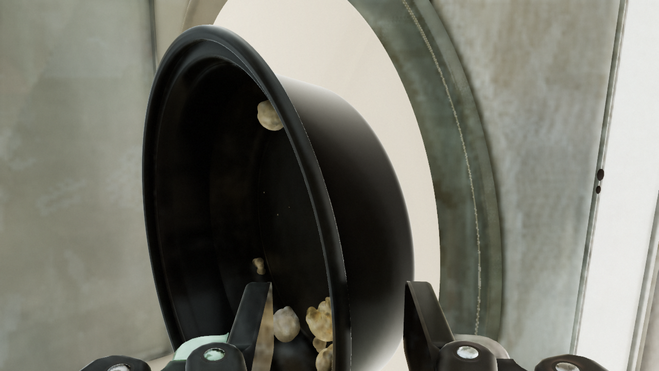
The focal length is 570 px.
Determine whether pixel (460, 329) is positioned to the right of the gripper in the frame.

yes

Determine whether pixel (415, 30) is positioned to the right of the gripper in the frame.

yes

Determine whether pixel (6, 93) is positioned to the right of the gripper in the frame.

no

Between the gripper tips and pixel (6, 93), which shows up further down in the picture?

the gripper tips

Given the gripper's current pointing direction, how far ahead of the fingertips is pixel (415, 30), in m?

0.050

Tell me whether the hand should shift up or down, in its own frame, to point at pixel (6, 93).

up

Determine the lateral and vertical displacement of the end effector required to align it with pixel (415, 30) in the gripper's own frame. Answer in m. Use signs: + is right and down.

[0.027, -0.080]

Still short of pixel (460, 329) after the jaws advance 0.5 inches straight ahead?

yes

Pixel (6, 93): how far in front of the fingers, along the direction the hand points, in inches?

8.4

